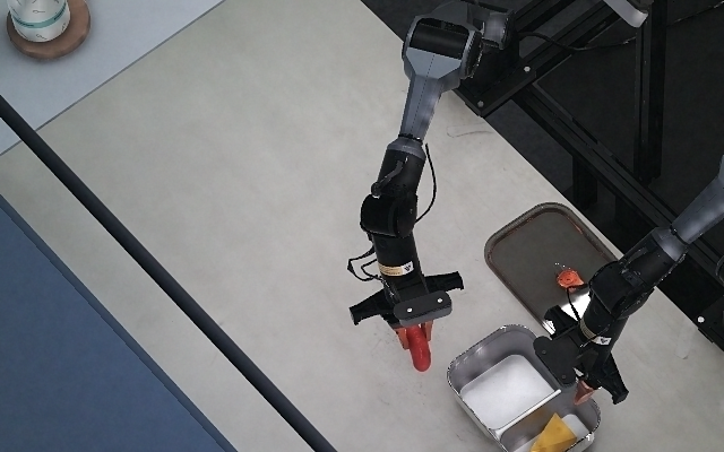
The photo places the wooden roll holder located at (54, 50) at a depth of 448cm.
Going straight from the wooden roll holder located at (54, 50) to the point at (417, 125) covers 77cm.
The distance separating the point at (13, 191) and the point at (279, 28) is roughly 49cm.
The real-world distance between the point at (594, 41) and the point at (324, 427) is approximately 79cm.
Measured in 3D, the distance from the point at (248, 18) to the point at (415, 331) is 69cm.
